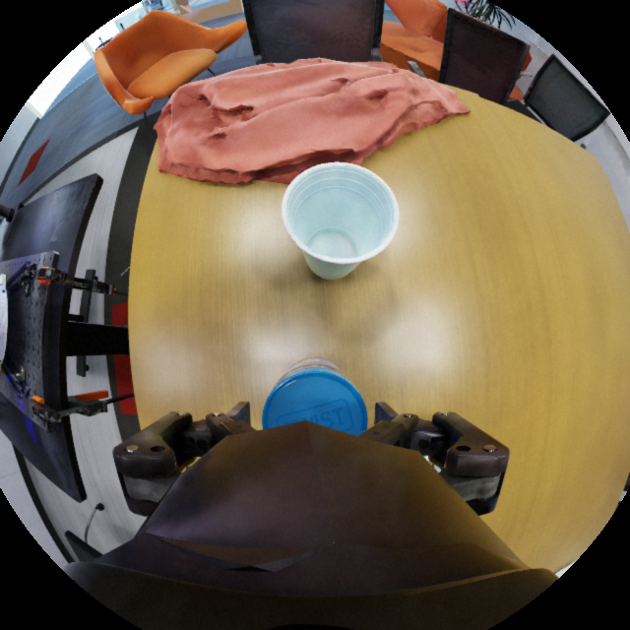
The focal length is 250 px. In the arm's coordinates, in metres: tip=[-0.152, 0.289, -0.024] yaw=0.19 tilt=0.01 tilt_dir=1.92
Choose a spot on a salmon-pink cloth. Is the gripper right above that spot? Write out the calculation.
Salmon-pink cloth: at (196, 121)
Where the gripper would land: (313, 409)
Error right in the image ≈ -0.191 m
Error up in the image ≈ 0.398 m
Image right, in the arm's axes = (cos(yaw), sin(yaw)) = (cos(0.19), sin(0.19)) = (0.982, 0.189)
Image up, in the arm's axes = (-sin(yaw), cos(yaw)) = (-0.189, 0.982)
Move = error right × image right + error up × image up = -0.191 × (0.982, 0.189) + 0.398 × (-0.189, 0.982) = (-0.263, 0.355) m
Target = tip + move = (-0.152, 0.289) + (-0.263, 0.355) = (-0.415, 0.644) m
Distance to move = √((-0.263)² + 0.355²) = 0.442 m
Lined up (within 0.02 m)? 0.442 ≥ 0.02, so no
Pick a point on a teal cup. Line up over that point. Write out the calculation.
Teal cup: at (328, 204)
Where the gripper would land: (313, 409)
Error right in the image ≈ 0.016 m
Error up in the image ≈ 0.194 m
Image right, in the arm's axes = (cos(yaw), sin(yaw)) = (cos(0.19), sin(0.19)) = (0.982, 0.189)
Image up, in the arm's axes = (-sin(yaw), cos(yaw)) = (-0.189, 0.982)
Move = error right × image right + error up × image up = 0.016 × (0.982, 0.189) + 0.194 × (-0.189, 0.982) = (-0.021, 0.194) m
Target = tip + move = (-0.152, 0.289) + (-0.021, 0.194) = (-0.173, 0.483) m
Distance to move = √((-0.021)² + 0.194²) = 0.195 m
Lined up before moving (within 0.02 m)? 0.195 ≥ 0.02, so no
